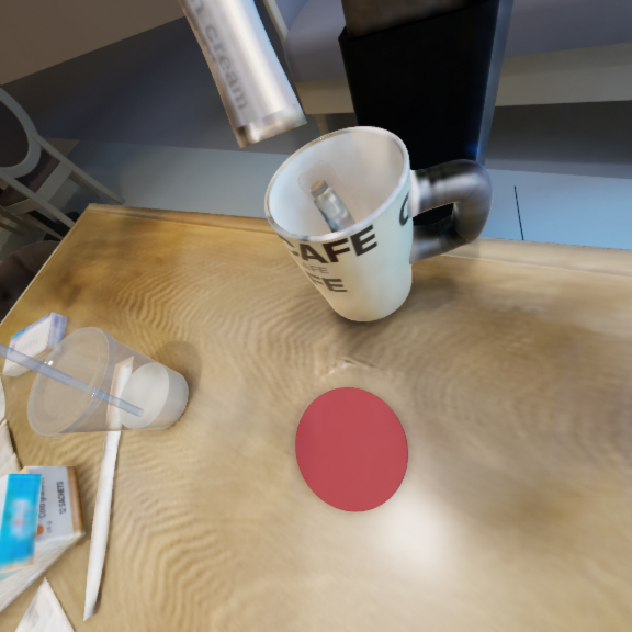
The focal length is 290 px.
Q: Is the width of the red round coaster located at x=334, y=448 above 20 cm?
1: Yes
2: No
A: 2
